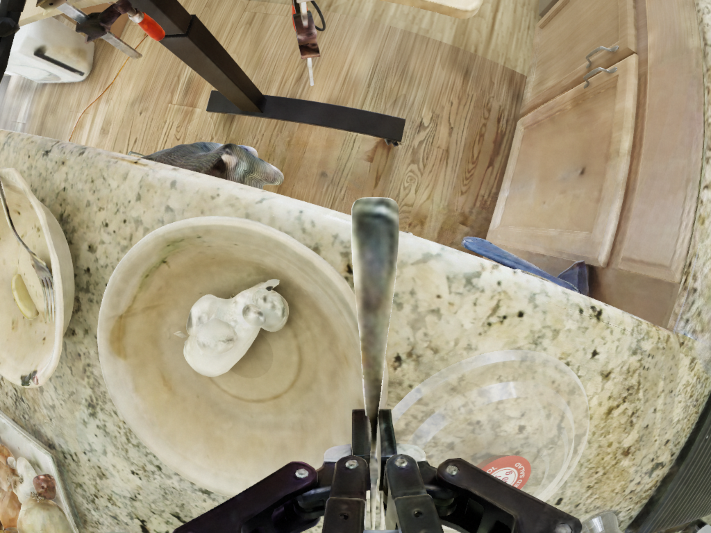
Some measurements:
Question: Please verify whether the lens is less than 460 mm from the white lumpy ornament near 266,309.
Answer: Yes

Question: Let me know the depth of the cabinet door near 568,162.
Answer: 638 mm

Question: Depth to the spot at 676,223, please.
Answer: 309 mm

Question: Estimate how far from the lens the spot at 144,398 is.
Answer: 220 mm

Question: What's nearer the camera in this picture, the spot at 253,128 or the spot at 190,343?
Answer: The spot at 190,343

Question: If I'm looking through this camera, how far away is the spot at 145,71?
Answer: 1075 mm

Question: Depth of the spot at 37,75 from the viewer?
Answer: 941 mm

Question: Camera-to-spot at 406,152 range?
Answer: 1112 mm

